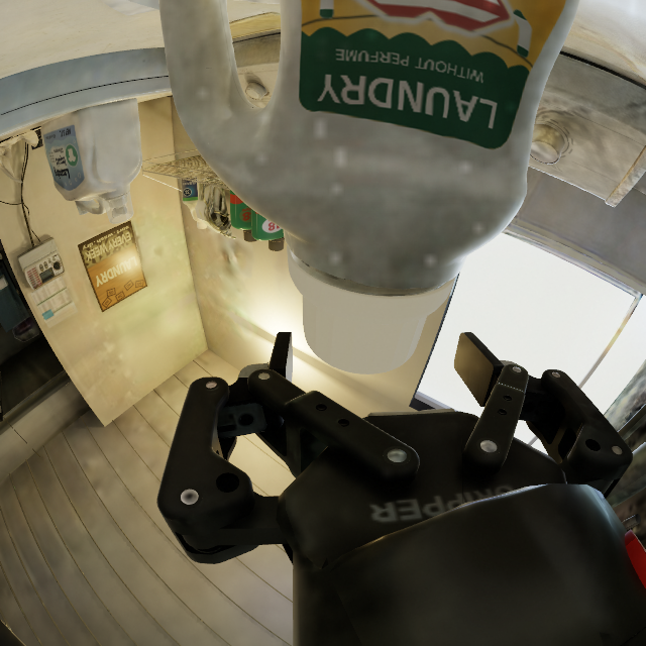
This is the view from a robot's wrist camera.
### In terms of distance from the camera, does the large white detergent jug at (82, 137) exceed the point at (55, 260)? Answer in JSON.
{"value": false}

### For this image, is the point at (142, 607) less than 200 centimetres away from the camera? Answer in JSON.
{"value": true}

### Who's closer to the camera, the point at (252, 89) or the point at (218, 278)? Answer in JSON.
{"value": "point at (252, 89)"}

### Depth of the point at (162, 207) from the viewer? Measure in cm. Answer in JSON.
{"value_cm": 139.4}

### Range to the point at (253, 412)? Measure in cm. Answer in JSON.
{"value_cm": 10.9}

